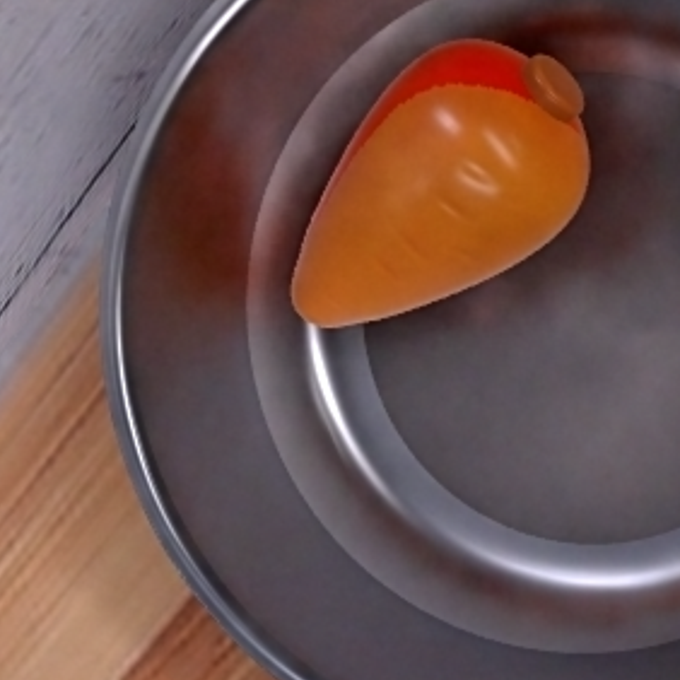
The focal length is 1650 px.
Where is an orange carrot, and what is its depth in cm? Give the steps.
Position in the image: (435, 160)
Opposite edges: (387, 317), (527, 56)
Size in the image = sqrt((527 - 387)^2 + (317 - 56)^2) = 296 px
True size: about 4.4 cm
Distance from the camera = focal length * true size / size in the image = 1650 * 4.4 / 296 = 24.5 cm
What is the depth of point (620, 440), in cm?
26.3
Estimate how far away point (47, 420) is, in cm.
29.4
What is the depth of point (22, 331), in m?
0.292
